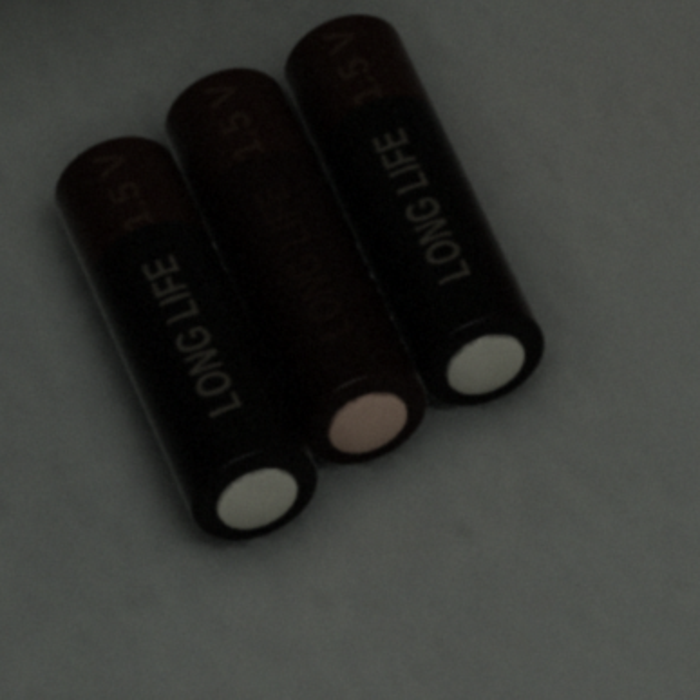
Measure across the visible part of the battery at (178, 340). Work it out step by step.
Actual size ≈ 1.4 cm
Edges: (125, 365), (243, 310)
Size in pixels = √((243 − 125)² + (365 − 310)²) = 130 px
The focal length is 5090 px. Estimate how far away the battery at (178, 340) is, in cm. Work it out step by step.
Depth = focal length × actual size / size in pixels = 5090 × 1.4 / 130 = 54.8 cm
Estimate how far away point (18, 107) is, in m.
0.58
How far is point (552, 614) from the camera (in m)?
0.53
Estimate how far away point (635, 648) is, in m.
0.53
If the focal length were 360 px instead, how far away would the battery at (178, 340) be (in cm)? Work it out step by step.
Depth = focal length × actual size / size in pixels = 360 × 1.4 / 130 = 3.9 cm
